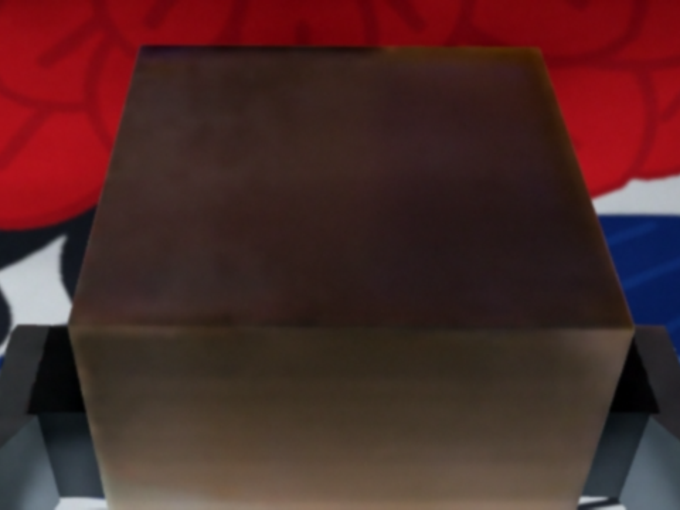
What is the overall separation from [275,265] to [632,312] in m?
0.157

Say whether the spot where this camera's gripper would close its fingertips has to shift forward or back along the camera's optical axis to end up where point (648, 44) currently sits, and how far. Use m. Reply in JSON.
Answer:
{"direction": "forward", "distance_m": 0.052}

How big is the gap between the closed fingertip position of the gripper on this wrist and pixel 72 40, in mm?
87

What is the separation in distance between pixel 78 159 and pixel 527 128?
11.2cm

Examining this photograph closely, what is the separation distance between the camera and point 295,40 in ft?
0.627

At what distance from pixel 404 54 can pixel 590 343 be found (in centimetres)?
5.7

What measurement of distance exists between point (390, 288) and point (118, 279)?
2.9cm

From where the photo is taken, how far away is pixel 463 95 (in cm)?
13.5

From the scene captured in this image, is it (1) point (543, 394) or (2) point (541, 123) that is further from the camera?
(2) point (541, 123)

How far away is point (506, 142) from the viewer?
12.7 centimetres

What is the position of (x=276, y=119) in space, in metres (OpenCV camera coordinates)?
(-0.008, -0.018, 0.129)

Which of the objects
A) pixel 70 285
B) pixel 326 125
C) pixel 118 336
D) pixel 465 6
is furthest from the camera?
pixel 70 285

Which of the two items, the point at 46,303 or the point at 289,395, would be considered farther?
the point at 46,303

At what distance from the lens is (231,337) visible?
0.336ft

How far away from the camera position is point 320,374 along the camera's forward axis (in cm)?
10.6

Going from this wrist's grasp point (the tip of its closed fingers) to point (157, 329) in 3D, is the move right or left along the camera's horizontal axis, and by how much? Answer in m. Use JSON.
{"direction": "left", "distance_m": 0.018}

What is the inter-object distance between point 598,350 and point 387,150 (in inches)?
1.47

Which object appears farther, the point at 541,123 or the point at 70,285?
the point at 70,285

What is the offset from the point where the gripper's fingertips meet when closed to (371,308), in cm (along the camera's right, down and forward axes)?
(0.4, -0.8, -3.7)

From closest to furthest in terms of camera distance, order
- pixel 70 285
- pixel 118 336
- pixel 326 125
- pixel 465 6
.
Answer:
pixel 118 336 < pixel 326 125 < pixel 465 6 < pixel 70 285

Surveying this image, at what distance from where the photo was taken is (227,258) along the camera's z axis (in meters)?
0.109

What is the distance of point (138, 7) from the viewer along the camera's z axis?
0.600 feet

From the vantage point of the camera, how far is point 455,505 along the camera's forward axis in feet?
0.403

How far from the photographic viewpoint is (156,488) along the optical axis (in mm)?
120

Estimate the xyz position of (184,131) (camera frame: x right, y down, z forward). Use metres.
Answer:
(-0.020, -0.016, 0.127)

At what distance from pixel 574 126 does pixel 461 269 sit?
0.350 ft

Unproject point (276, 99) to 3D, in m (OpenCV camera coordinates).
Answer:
(-0.009, -0.021, 0.133)
